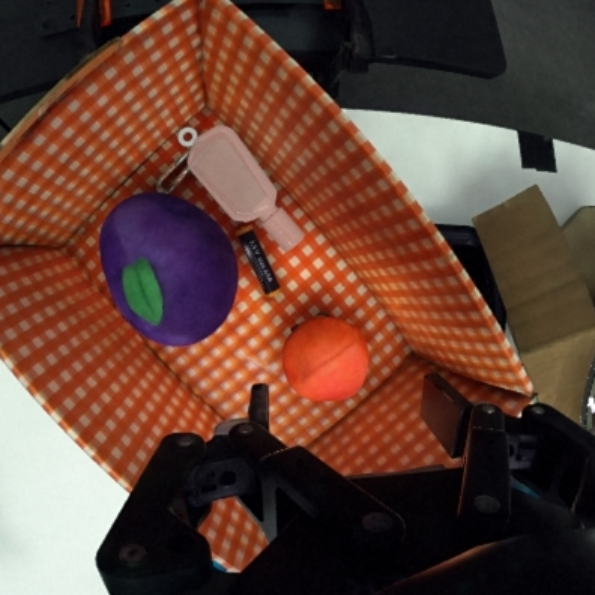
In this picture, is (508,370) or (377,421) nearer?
(508,370)

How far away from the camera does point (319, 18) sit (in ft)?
0.982

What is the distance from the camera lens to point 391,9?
0.309 meters

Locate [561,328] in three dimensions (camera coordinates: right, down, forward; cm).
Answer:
(16.9, 1.7, 21.4)

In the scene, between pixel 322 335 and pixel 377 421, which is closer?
pixel 322 335

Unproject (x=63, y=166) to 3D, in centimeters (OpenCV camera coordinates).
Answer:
(-11.3, -6.7, 16.3)

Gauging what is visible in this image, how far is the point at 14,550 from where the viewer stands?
271mm

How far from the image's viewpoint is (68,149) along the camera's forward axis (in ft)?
0.514

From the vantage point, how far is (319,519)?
75mm

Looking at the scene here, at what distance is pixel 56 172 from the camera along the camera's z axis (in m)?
0.162

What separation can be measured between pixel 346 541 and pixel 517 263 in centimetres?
23.9

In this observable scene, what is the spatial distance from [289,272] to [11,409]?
9.97 inches

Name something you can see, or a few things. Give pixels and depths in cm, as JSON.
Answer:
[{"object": "reddish-orange toy", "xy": [334, 347], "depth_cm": 20.5}, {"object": "purple eggplant toy", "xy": [173, 290], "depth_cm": 16.9}]

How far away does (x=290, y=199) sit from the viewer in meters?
0.238

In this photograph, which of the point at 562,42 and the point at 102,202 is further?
the point at 562,42

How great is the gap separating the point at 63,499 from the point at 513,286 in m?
0.402

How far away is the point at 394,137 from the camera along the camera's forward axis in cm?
28.4

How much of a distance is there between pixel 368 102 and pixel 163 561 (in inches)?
46.12
